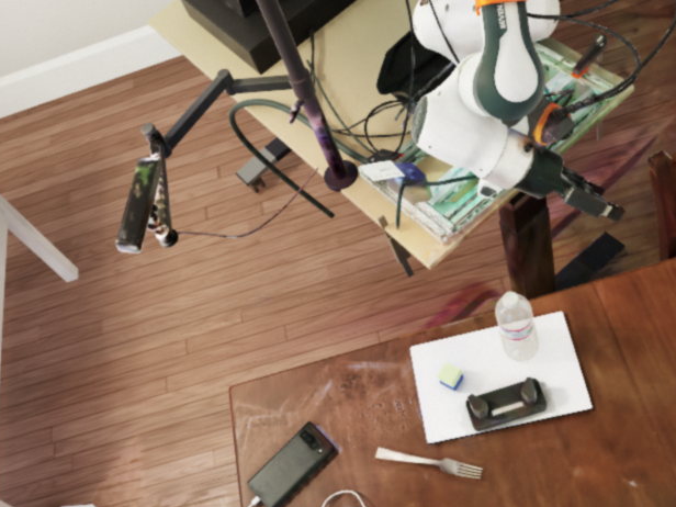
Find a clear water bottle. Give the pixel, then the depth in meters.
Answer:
(525, 338), 1.460 meters

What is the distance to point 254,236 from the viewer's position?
9.394ft

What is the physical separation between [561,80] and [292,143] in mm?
626

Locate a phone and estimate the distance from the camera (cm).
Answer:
(277, 475), 155.1 cm

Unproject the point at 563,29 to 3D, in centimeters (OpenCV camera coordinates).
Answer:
(80.9, -80.5, 296.8)

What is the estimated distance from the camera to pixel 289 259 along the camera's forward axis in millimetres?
2771

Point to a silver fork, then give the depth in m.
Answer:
[385, 453], 1.525 m

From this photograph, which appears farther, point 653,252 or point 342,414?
point 653,252

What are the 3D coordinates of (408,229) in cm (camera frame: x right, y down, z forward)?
(14.9, -5.0, 174.7)

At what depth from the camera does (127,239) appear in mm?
1313

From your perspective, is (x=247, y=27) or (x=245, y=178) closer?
(x=247, y=27)

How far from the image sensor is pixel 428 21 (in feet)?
4.76

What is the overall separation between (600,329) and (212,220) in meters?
1.72

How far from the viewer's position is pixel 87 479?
2.55 metres

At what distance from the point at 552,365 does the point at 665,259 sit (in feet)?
1.11

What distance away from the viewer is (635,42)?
2845mm

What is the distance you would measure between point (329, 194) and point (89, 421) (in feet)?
3.56

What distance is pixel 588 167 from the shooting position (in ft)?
8.64

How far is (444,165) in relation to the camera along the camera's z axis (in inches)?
71.24

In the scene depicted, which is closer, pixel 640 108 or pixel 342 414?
pixel 342 414
